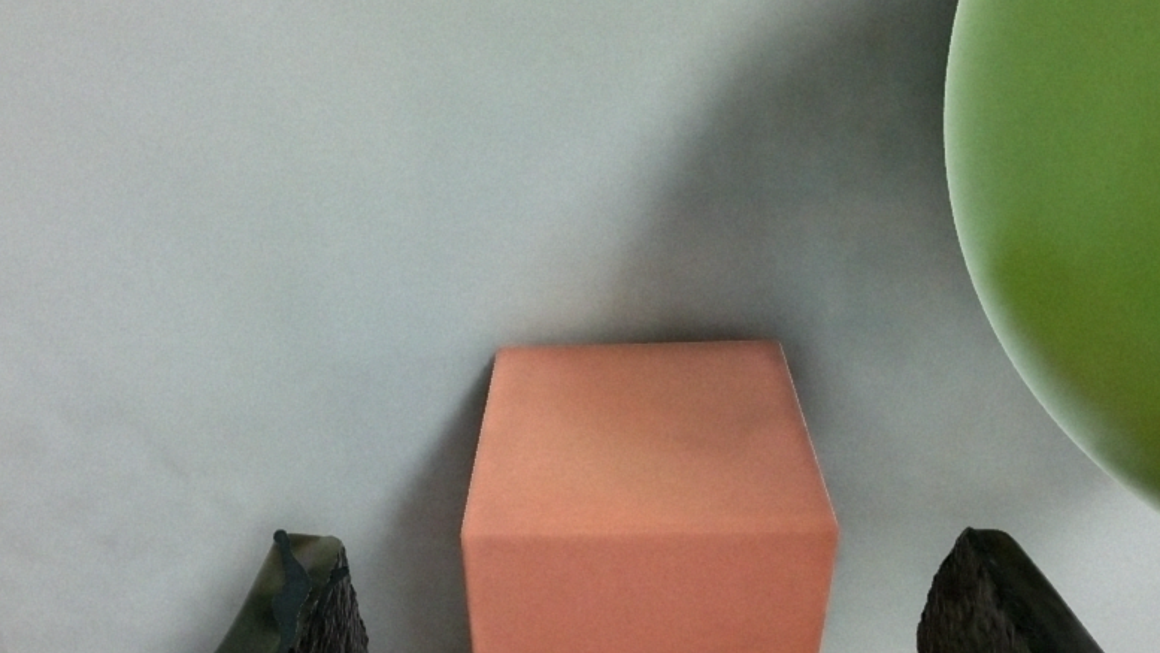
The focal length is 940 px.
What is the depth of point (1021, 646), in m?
0.08
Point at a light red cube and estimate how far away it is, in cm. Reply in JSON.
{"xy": [626, 616], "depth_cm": 8.9}
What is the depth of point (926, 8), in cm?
9.6
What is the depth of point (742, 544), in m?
0.09
